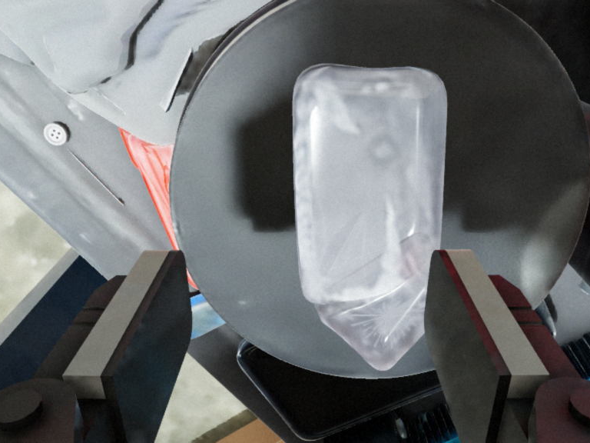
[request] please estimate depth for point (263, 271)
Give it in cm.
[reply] 14.4
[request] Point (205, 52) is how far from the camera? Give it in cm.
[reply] 18.5
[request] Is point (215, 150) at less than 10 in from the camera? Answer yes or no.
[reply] yes
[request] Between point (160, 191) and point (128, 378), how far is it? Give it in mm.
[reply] 187
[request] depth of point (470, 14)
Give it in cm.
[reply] 11.2
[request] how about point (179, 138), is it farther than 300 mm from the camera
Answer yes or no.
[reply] no
